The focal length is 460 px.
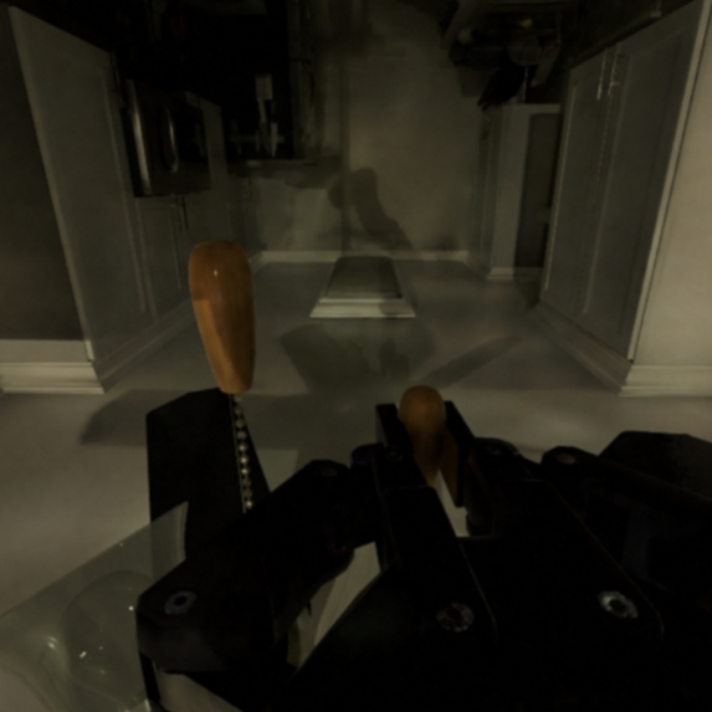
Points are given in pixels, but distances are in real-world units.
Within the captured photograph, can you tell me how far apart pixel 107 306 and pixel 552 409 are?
4.927 feet

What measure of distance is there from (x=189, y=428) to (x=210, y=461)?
104mm

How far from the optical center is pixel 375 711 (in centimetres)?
6.2

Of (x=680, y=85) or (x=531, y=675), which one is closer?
(x=531, y=675)

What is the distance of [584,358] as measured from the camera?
1.695 m

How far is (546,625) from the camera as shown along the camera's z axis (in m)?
0.074

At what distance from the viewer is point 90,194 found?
150.4 cm

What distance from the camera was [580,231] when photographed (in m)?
1.824

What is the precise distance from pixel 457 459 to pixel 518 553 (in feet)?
0.145

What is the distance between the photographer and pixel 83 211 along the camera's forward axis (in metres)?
1.471

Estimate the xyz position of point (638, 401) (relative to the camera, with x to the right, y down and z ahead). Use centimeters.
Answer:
(86.3, 14.1, 139.9)

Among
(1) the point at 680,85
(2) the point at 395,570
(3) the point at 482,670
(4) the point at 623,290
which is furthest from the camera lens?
(4) the point at 623,290

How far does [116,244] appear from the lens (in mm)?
1659

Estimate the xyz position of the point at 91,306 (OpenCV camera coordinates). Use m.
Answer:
(-0.864, -0.161, 1.509)

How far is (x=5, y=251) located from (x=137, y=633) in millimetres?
1713

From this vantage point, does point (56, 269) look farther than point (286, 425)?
Yes

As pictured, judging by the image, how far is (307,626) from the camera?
38.1 cm

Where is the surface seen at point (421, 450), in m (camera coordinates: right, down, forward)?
(0.022, 0.031, 0.150)

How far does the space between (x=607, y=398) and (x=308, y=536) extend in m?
1.525

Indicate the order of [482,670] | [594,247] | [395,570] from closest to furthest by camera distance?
[482,670]
[395,570]
[594,247]

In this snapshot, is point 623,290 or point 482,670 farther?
point 623,290

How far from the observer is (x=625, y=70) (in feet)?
4.916

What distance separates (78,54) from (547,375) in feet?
6.037
